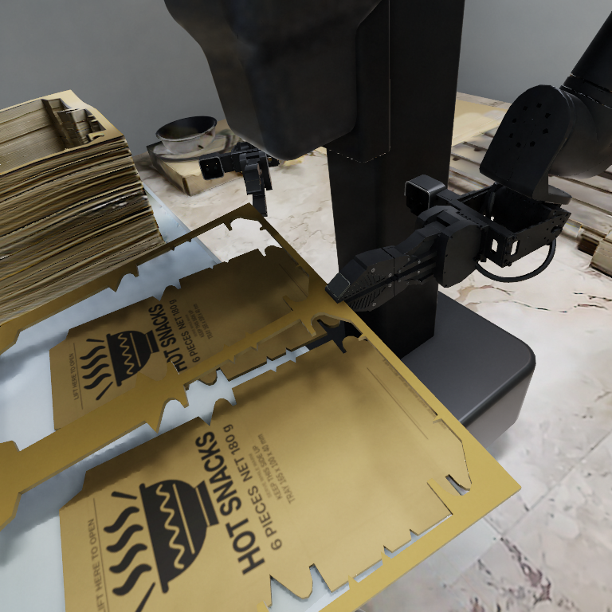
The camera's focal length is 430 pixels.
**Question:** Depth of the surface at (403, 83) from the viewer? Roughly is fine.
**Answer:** 63 centimeters

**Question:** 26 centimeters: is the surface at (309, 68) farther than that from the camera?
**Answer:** yes

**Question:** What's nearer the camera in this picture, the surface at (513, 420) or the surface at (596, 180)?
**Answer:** the surface at (513, 420)

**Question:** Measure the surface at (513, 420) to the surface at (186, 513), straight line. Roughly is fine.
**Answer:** 95 centimeters

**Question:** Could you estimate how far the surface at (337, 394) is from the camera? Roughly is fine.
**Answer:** 48 centimeters

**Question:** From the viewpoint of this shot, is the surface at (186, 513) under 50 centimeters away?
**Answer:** yes

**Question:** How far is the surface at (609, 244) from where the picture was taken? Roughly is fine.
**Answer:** 158 centimeters

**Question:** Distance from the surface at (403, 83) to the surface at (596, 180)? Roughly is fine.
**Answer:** 172 centimeters

